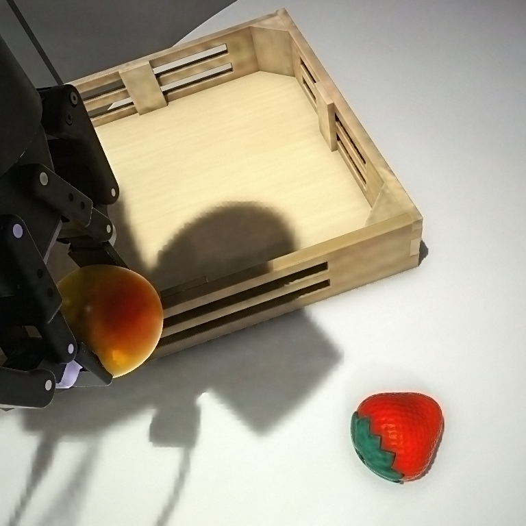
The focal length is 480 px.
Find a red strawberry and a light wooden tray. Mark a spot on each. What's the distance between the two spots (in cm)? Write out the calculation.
Red strawberry: pixel (405, 438), depth ≈ 23.5 cm
Light wooden tray: pixel (231, 222), depth ≈ 38.3 cm
Gap across the image ≈ 15.0 cm
Depth gap = 38.3 - 23.5 = 14.8 cm
Distance = √(gap across the image² + depth gap²) = √(15.0² + 14.8²) = 21.1 cm
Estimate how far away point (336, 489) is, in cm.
26.7
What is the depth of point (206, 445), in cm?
29.3
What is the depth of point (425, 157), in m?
0.390
